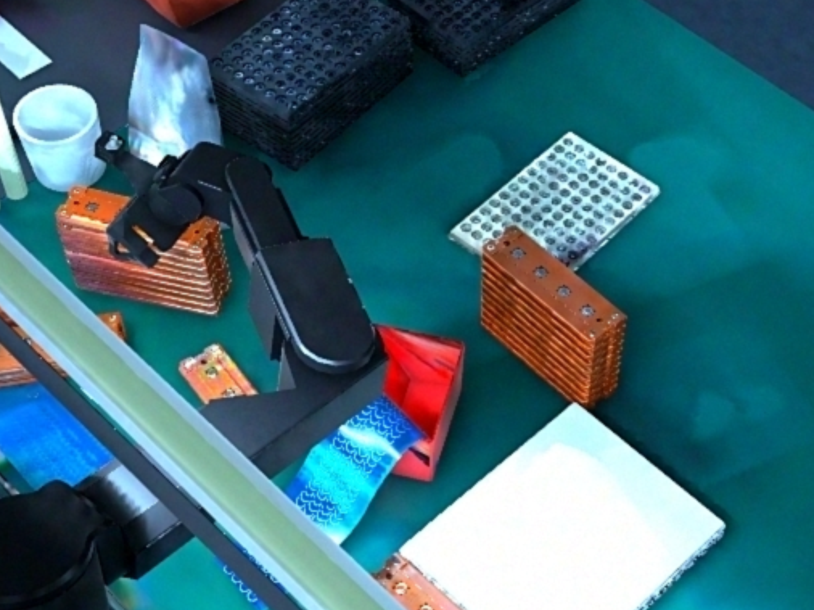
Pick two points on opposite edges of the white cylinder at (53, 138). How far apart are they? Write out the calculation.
Real size ≈ 10.3 cm
Edges: (22, 145), (101, 129)
Size in the image = √((101 − 22)² + (145 − 129)²) = 81 px
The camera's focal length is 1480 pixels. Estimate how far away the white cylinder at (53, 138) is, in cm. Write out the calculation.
Distance = focal length × real size ÷ size in the image = 1480 × 10.3 ÷ 81 = 188.2 cm
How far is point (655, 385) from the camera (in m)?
1.881
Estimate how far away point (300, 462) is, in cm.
179.0
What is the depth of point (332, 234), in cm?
201.0
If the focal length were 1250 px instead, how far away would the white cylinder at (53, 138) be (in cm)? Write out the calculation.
Distance = focal length × real size ÷ size in the image = 1250 × 10.3 ÷ 81 = 159.0 cm
